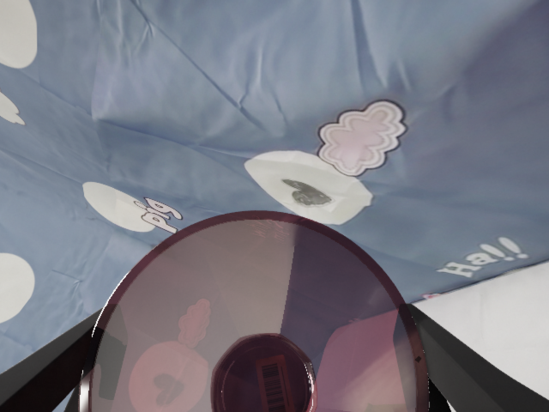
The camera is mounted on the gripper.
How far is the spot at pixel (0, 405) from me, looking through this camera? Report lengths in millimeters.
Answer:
The spot at pixel (0, 405) sits about 60 mm away.
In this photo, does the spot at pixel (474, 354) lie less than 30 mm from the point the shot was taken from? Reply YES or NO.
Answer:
NO
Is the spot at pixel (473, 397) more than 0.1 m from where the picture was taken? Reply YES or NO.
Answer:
NO
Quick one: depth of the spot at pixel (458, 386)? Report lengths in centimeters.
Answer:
Roughly 7.1 cm.
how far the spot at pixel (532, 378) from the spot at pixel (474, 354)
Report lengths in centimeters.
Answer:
approx 34.2 cm
